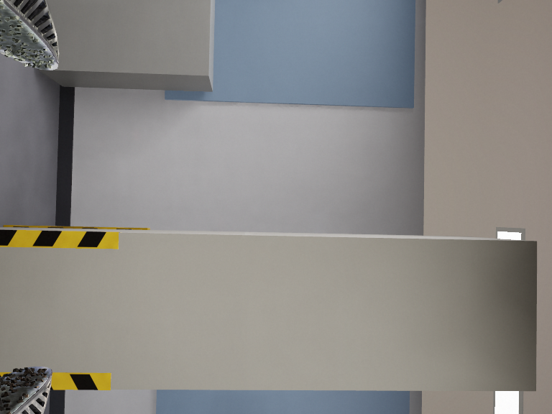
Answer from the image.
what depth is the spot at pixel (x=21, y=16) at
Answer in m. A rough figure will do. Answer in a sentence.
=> Relative to the camera, the spot at pixel (x=21, y=16) sits at a depth of 0.14 m.
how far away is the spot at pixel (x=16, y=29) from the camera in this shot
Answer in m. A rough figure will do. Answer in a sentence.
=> The spot at pixel (x=16, y=29) appears at a camera distance of 0.15 m.
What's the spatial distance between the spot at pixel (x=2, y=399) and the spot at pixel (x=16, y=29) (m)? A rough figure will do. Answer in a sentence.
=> The segment joining the spot at pixel (x=2, y=399) and the spot at pixel (x=16, y=29) has a length of 0.10 m.
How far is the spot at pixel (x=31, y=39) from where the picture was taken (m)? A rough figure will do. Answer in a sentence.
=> The range from the camera to the spot at pixel (x=31, y=39) is 0.15 m.
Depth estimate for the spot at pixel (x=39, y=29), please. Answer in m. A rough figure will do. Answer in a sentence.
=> From the viewpoint of this photo, the spot at pixel (x=39, y=29) is 0.15 m away.
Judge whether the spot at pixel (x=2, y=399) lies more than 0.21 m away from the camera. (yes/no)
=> no
